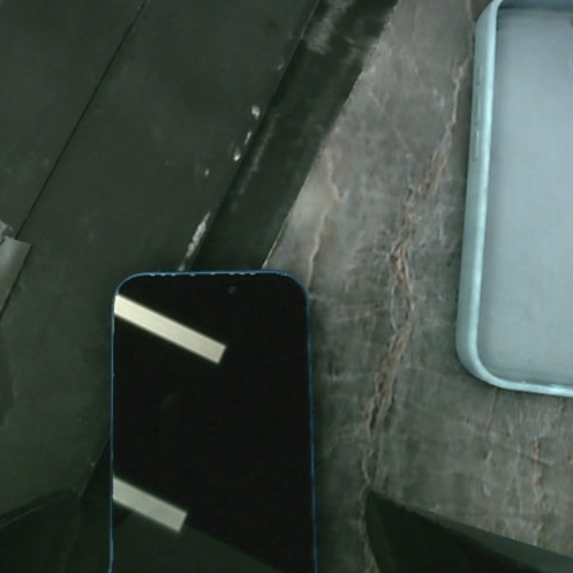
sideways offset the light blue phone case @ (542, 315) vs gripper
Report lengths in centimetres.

right 11.9cm

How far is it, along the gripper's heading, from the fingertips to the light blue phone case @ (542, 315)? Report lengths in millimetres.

45mm

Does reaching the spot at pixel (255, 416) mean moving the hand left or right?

right

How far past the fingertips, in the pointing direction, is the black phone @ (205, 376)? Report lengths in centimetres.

3.0cm

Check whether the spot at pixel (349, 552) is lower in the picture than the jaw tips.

yes

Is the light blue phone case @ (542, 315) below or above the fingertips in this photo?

above

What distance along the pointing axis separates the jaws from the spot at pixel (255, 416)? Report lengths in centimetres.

2.5cm

